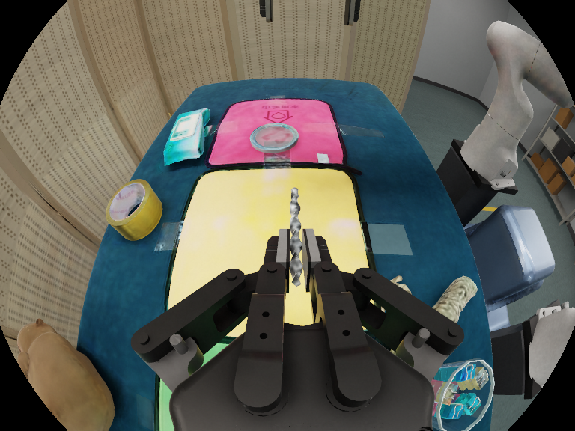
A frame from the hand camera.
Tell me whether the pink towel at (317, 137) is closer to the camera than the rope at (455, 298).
no

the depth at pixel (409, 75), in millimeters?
It's 1062 millimeters away.

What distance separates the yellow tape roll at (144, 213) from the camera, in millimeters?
Approximately 285 millimeters.

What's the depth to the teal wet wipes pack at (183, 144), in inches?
The depth is 15.1 inches.

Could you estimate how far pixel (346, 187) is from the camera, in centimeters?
It's 35.7 centimeters away.

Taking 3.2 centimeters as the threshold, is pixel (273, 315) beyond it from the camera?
yes

